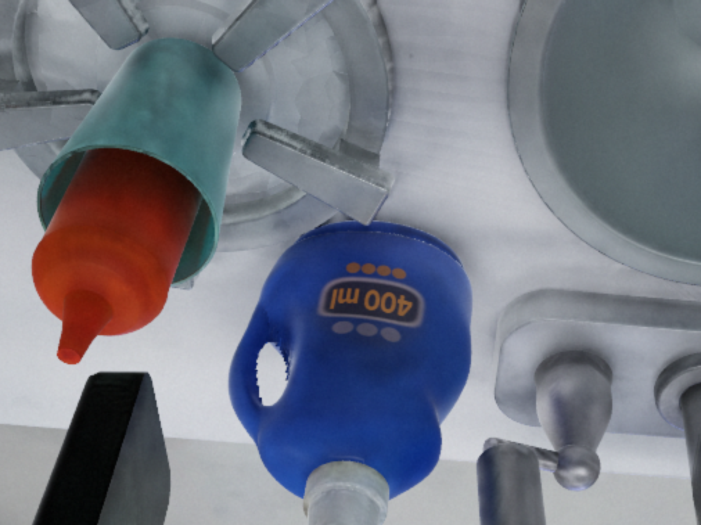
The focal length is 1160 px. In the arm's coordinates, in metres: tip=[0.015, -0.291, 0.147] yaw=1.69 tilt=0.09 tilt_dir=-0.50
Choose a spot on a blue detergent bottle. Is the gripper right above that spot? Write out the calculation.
Blue detergent bottle: at (352, 392)
Going straight down, the gripper lands: above the picture
Gap right in the picture: about -0.030 m
Gap up in the picture: about -0.136 m
Picture right, in the arm's axes = (cos(yaw), sin(yaw)) = (cos(1.69), sin(1.69)) = (-0.119, 0.993)
Picture up, in the arm's axes = (-sin(yaw), cos(yaw)) = (-0.993, -0.119)
Move = gap right * picture right + gap up * picture up = -0.030 * (-0.119, 0.993) + (-0.136) * (-0.993, -0.119) = (0.139, -0.014) m
New position = tip + move = (0.015, -0.291) + (0.139, -0.014) = (0.154, -0.305) m
Length of the move = sqrt(0.139^2 + (-0.014)^2) = 0.140 m
Lined up (within 0.02 m)? 0.140 >= 0.02, so no
